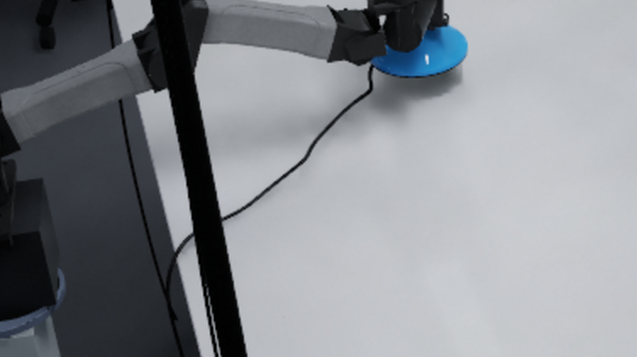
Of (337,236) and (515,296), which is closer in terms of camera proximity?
(515,296)

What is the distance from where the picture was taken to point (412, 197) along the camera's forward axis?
2638 millimetres

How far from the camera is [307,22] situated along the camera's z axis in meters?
2.67

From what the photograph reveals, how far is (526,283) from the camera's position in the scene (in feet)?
8.01

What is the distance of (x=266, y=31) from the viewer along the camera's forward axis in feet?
8.75

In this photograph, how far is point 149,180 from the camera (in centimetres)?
425.8

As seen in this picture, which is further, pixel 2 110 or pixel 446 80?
pixel 446 80

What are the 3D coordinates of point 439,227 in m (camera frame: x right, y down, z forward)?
(0.154, 0.062, 2.568)

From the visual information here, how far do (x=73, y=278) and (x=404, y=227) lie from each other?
4.978ft

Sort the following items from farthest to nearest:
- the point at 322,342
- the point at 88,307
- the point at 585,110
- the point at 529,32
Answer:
the point at 88,307, the point at 529,32, the point at 585,110, the point at 322,342

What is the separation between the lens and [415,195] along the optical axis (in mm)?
2641

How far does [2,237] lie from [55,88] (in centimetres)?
20.9

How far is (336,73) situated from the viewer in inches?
116.30

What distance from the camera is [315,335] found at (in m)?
2.40

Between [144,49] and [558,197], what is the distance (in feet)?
1.87

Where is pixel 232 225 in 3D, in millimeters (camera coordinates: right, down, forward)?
(-112, 62, 2631)

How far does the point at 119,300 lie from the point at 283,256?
1.38m

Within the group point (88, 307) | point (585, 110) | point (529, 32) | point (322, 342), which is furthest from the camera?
point (88, 307)

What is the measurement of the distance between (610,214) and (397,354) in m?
0.38

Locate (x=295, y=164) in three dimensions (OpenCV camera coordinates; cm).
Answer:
(-3.1, -1.8, 268.8)

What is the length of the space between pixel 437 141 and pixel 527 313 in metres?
0.43

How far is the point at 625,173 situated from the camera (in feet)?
8.61

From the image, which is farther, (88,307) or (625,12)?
(88,307)
